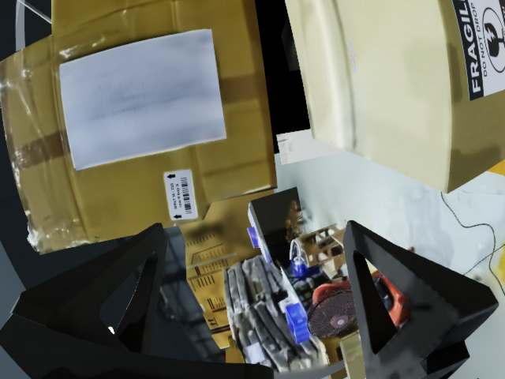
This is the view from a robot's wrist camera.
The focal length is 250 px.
pixel (454, 124) lateral displacement from the jaws (m): right: 0.15
gripper advance to level with pixel (454, 124) (m): 0.05
pixel (396, 124) left-right offset from the jaws (m): right: 0.13
left/right shift for pixel (136, 211) (m): left: 0.22
